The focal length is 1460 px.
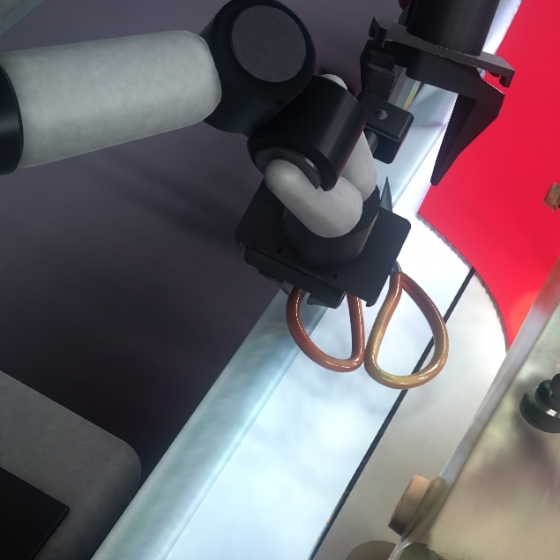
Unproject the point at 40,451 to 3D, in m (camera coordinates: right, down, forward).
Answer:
(-0.271, 0.194, 1.648)

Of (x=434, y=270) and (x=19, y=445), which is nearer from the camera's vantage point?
(x=434, y=270)

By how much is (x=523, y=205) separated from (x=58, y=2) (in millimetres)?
1491

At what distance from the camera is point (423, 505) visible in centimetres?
72.1

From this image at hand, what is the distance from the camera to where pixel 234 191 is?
7.673ft

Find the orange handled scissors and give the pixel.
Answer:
(421, 300)

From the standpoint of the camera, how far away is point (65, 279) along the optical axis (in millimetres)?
2112

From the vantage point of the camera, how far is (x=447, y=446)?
1.046 m

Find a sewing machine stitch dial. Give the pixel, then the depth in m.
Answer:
(416, 496), 0.727 m

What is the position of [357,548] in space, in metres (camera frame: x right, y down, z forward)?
(0.051, 0.178, 0.963)

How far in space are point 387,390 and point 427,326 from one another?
80 mm

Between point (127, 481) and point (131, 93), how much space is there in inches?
38.05

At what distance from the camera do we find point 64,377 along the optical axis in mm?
1987

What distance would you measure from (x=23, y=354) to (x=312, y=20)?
1.022m

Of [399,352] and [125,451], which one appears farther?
[125,451]

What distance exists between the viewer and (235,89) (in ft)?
2.621

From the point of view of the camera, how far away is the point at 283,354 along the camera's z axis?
1068 millimetres

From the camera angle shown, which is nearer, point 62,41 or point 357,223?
point 357,223

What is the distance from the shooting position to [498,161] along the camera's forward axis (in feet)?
4.223
